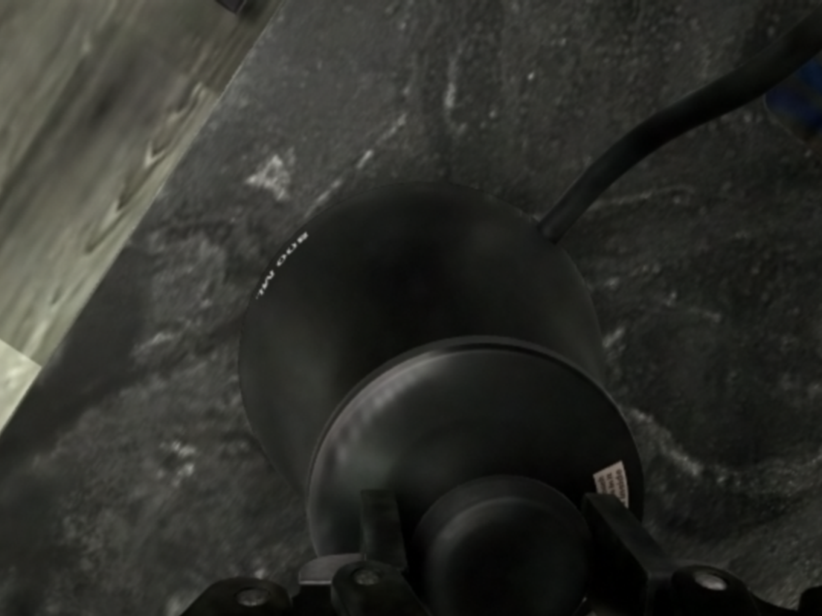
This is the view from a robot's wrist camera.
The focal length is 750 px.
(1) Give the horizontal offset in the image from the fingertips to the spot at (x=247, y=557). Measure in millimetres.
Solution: 77 millimeters left
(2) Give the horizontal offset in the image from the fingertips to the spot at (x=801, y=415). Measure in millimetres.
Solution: 181 millimeters right
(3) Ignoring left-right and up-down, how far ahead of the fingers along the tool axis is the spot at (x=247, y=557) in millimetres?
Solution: 172 millimeters
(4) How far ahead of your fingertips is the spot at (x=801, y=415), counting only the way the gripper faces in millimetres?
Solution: 173 millimeters
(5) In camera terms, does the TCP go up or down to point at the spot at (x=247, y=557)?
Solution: Down
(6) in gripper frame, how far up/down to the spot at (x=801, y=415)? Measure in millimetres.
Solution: 29 millimeters down
